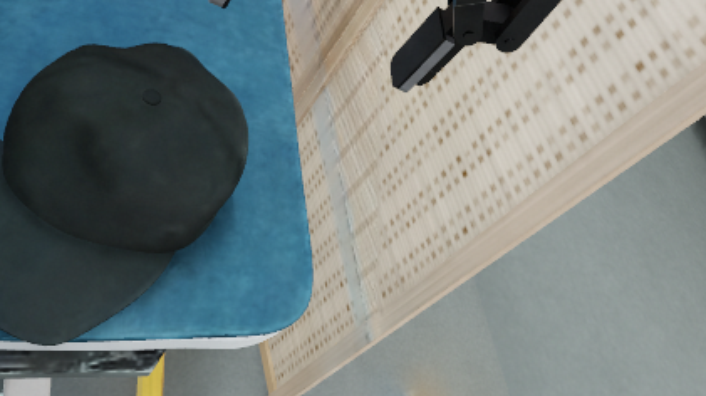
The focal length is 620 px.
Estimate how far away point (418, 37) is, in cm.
28.6
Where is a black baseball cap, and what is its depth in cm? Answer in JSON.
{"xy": [160, 128], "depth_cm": 46.5}
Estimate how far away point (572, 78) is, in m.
0.65
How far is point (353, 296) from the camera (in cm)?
99.4
